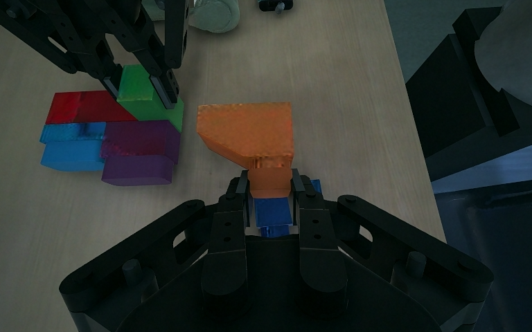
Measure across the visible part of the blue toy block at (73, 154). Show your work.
Real size: about 5.0 cm
Edge pixels: (72, 123), (74, 171)
Size in the image = sqrt((74 - 72)^2 + (171 - 123)^2) = 48 px
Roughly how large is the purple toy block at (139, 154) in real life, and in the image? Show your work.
Real size: about 6.2 cm
Edge pixels: (138, 121), (141, 185)
Size in the image = sqrt((141 - 138)^2 + (185 - 121)^2) = 64 px
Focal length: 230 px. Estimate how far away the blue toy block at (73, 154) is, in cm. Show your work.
Distance from the camera = focal length * real size / size in the image = 230 * 5.0 / 48 = 24.0 cm
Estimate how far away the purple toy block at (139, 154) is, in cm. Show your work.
Distance from the camera = focal length * real size / size in the image = 230 * 6.2 / 64 = 22.3 cm
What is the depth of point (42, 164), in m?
0.220
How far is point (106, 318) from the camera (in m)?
0.067
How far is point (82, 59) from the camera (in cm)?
17.4
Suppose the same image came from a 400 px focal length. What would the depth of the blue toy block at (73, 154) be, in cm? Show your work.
Distance from the camera = focal length * real size / size in the image = 400 * 5.0 / 48 = 41.7 cm
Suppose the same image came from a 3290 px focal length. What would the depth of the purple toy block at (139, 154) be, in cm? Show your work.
Distance from the camera = focal length * real size / size in the image = 3290 * 6.2 / 64 = 318.7 cm
